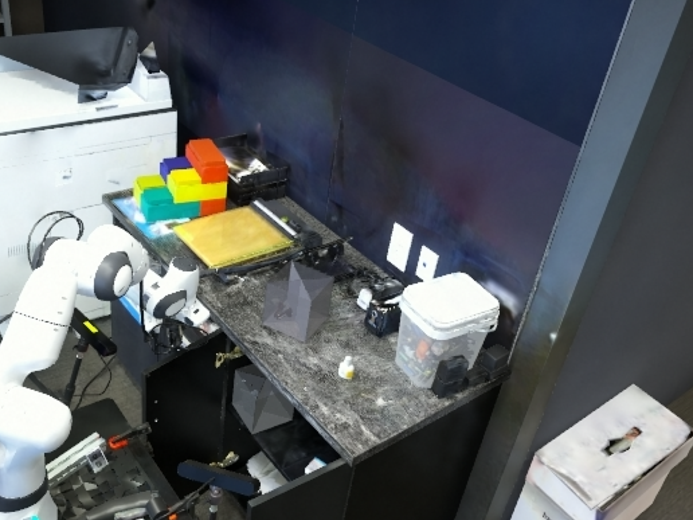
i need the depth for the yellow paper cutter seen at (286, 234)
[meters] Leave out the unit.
2.56
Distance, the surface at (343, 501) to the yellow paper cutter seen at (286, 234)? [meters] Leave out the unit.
0.95
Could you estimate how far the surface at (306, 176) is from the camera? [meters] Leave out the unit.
2.76
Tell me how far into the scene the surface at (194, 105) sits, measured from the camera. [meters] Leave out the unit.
3.27
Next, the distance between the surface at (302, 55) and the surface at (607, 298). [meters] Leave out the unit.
1.30
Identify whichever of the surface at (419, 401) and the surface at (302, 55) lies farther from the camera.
surface at (302, 55)
